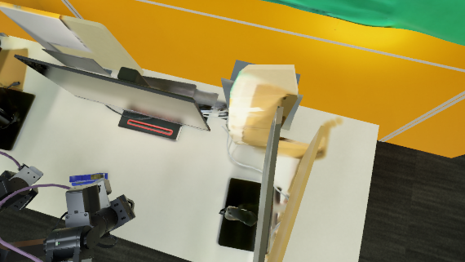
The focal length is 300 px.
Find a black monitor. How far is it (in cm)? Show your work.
Location: (243, 201)
Endpoints: (220, 210), (272, 215)
Span in the image = √((272 − 220)² + (215 − 210)²) = 52 px
Actual span ≈ 17.9 cm
Depth = focal length × actual span / span in the image = 300 × 17.9 / 52 = 103.3 cm
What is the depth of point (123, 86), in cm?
77.4
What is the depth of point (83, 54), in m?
1.15
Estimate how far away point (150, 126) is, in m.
1.13
